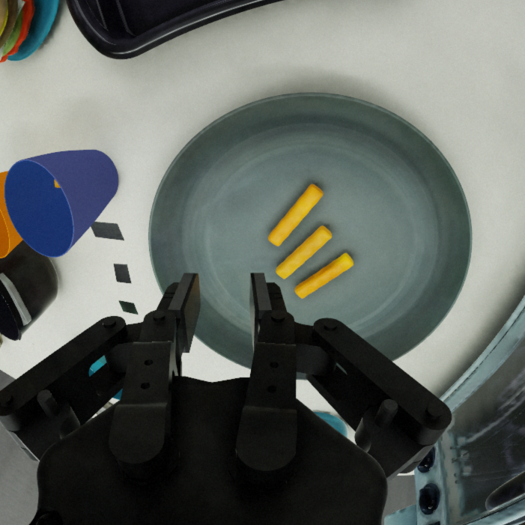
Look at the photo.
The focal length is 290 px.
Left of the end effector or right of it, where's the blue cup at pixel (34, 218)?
left
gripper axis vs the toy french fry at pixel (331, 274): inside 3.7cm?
no
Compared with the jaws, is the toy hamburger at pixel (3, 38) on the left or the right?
left
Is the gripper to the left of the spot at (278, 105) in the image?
yes
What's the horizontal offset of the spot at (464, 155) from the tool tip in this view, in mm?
176 right
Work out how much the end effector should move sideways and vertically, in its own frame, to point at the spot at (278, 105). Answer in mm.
31 right, then 95 up
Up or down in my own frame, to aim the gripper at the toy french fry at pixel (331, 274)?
down
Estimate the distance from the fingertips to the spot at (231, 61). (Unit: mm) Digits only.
158
